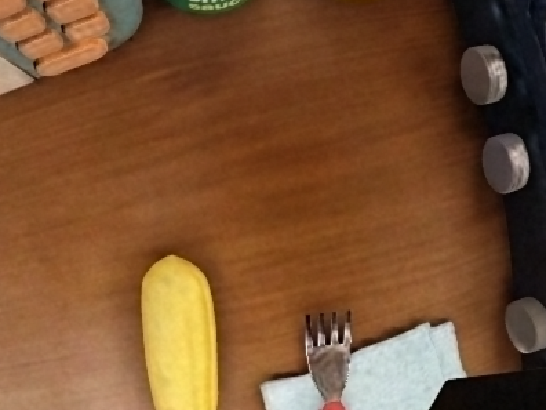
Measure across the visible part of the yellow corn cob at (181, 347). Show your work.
Actual size ≈ 3.2 cm
Endpoints: (145, 351), (216, 345)
Size in pixels = √((216 - 145)² + (351 - 345)²) = 71 px
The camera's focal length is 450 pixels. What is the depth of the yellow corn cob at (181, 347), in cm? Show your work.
Depth = focal length · actual size / size in pixels = 450 · 3.2 / 71 = 20.3 cm
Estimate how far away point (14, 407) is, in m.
0.221
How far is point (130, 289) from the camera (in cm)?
21.9
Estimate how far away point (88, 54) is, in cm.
19.2
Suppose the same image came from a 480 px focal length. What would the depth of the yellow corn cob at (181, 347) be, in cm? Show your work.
Depth = focal length · actual size / size in pixels = 480 · 3.2 / 71 = 21.6 cm
